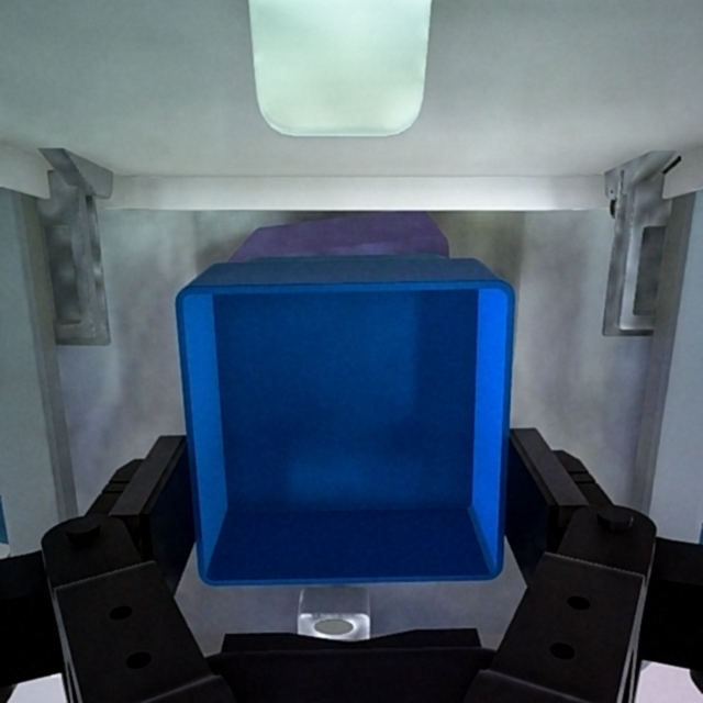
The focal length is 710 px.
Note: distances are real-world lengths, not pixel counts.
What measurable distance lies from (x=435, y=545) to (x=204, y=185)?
0.095m

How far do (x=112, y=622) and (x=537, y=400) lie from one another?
7.87 inches

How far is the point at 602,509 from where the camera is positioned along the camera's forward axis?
10.9 cm

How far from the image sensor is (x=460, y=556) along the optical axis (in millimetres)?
159

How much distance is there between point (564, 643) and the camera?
74 millimetres

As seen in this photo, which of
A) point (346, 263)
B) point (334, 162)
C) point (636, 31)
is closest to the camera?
point (636, 31)

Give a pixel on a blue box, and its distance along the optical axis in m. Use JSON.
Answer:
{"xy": [321, 430], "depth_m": 0.174}

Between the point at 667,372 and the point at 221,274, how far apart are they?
0.294 feet

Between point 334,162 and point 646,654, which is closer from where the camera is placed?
point 646,654

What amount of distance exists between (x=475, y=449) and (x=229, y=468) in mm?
61

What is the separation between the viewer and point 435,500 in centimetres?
17.9

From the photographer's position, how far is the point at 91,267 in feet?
0.452

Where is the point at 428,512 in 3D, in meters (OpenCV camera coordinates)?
(0.019, 0.040, 0.178)

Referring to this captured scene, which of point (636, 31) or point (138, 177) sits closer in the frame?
point (636, 31)

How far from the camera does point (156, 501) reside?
119 millimetres

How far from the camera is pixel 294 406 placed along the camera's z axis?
0.566ft

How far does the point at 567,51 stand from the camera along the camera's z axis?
0.227ft

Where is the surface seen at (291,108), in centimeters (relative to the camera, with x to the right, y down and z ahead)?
(-0.3, -1.4, 4.0)
